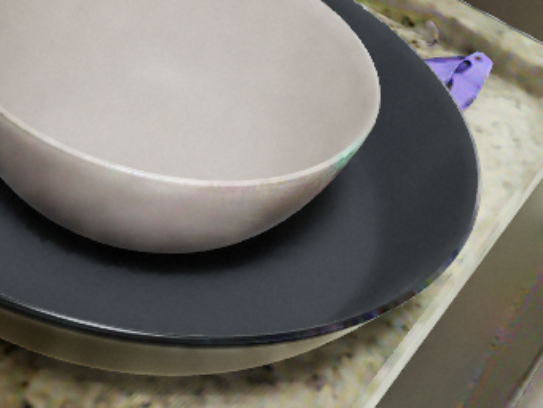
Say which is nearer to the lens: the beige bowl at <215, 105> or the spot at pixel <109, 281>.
the spot at pixel <109, 281>
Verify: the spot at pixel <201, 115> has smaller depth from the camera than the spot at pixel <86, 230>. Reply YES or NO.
NO
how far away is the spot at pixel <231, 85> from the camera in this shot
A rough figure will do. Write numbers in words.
forty centimetres
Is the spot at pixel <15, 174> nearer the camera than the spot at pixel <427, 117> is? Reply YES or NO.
YES
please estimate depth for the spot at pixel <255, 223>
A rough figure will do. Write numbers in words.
thirty-one centimetres
